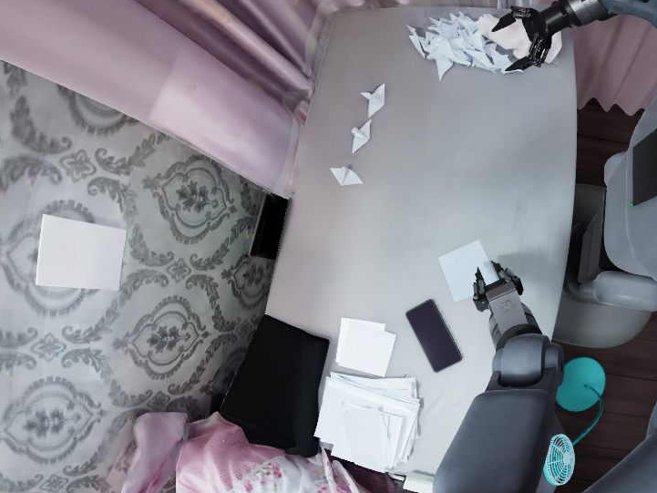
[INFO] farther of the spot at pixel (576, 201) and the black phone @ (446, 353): The spot at pixel (576, 201)
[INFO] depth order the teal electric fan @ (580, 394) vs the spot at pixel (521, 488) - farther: The teal electric fan @ (580, 394)
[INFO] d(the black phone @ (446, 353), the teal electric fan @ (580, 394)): 0.913 meters
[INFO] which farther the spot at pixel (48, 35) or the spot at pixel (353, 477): The spot at pixel (353, 477)
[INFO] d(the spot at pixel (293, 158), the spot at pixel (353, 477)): 0.827 meters
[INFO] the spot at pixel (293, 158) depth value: 0.942 meters
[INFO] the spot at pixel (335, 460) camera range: 0.775 meters
